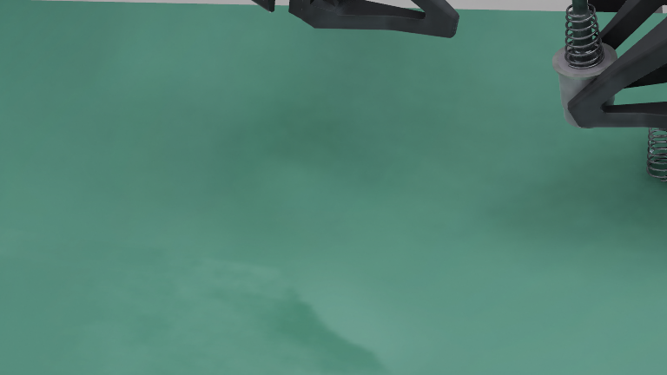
**Question:** Tell me how far into the scene the spot at pixel (x=16, y=26) sits, measured from the camera.
(A) 30.3cm (B) 16.8cm (C) 98.4cm (D) 54.6cm
**Answer:** (C)

**Question:** Work out which of the small dark coil spring at (x=598, y=48) and the spot at pixel (x=248, y=249) is closer to the camera.
(A) the small dark coil spring at (x=598, y=48) (B) the spot at pixel (x=248, y=249)
**Answer:** (A)

**Question:** Which is the far one, the spot at pixel (x=231, y=85) or the spot at pixel (x=578, y=67)?
(A) the spot at pixel (x=231, y=85) (B) the spot at pixel (x=578, y=67)
**Answer:** (A)

**Question:** Tell me how far into the scene the spot at pixel (x=247, y=126) sits, measured from the camera.
(A) 144.3cm (B) 81.8cm
**Answer:** (B)

**Question:** How far is the small dark coil spring at (x=598, y=48) away from the spot at pixel (x=231, y=85)?
(A) 60.0cm (B) 30.6cm
**Answer:** (B)

**Question:** Estimate the distance between the camera and the spot at pixel (x=66, y=343).
(A) 43.3cm (B) 69.5cm
**Answer:** (B)

**Question:** need distance the spot at pixel (x=66, y=343) to the spot at pixel (x=16, y=26)
(A) 36.5cm (B) 19.9cm
**Answer:** (A)

